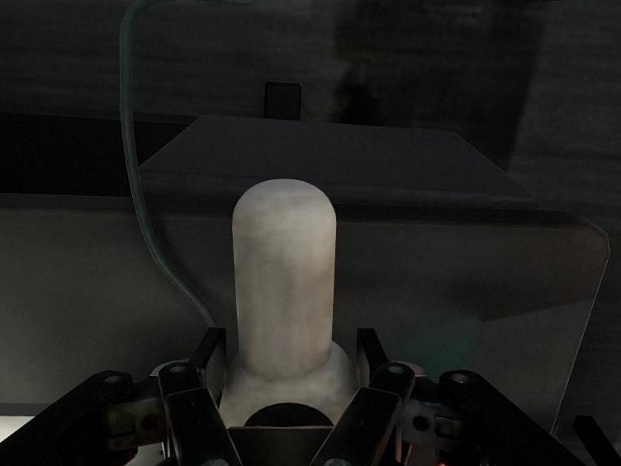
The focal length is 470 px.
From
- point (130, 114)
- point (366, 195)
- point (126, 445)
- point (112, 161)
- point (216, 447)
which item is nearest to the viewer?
point (216, 447)

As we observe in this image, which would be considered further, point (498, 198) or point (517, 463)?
point (498, 198)

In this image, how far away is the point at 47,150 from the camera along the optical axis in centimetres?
83.8

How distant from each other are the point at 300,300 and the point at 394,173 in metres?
0.194

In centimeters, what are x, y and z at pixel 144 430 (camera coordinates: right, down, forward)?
(-5.1, 6.0, 14.3)

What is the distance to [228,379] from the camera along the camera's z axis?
0.184 meters

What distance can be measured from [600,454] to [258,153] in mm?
1290

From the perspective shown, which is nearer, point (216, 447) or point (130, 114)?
point (216, 447)

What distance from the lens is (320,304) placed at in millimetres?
162

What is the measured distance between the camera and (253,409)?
6.64 inches

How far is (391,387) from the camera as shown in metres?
0.138

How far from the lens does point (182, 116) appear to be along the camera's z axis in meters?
0.879

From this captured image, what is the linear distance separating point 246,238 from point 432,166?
0.237 meters

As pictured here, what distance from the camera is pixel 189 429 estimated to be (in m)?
0.110

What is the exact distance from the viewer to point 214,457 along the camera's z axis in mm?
100

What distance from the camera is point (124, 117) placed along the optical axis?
0.235 metres

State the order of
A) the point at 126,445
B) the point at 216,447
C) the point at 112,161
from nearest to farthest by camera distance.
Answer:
1. the point at 216,447
2. the point at 126,445
3. the point at 112,161

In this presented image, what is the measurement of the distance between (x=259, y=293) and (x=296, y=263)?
17 mm

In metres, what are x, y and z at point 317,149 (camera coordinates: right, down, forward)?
(0.006, -0.066, 0.376)

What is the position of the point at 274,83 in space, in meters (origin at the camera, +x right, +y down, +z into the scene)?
(-0.068, -0.282, 0.881)

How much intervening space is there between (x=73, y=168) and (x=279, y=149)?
2.082ft

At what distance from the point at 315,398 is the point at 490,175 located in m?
0.238
